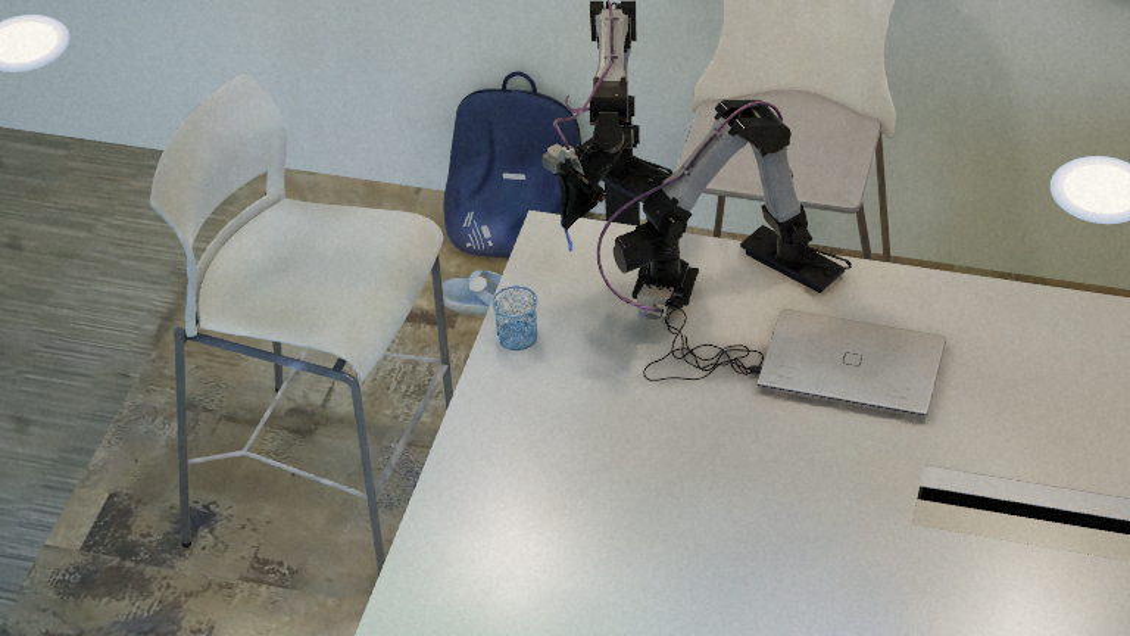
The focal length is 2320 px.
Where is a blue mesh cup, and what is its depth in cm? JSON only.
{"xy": [524, 331], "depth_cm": 452.3}
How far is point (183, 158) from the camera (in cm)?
504.5
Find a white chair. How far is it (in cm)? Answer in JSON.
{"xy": [243, 286], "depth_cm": 524.3}
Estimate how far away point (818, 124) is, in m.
5.52
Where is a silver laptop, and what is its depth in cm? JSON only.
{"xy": [832, 352], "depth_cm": 448.3}
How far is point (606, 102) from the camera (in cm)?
444.9
